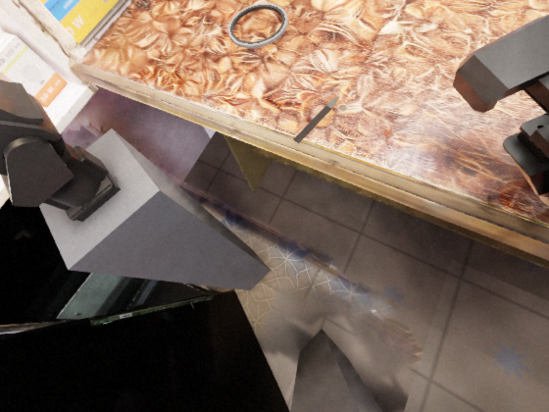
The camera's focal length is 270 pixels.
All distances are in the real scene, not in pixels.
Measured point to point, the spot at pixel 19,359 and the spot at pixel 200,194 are 112 cm apart.
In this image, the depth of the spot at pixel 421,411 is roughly 118 cm.
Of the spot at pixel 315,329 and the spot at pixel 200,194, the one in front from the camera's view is the spot at pixel 315,329.
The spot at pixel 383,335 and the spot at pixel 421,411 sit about 26 cm from each other.
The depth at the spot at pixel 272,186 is 151 cm.
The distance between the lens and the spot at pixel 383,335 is 126 cm.
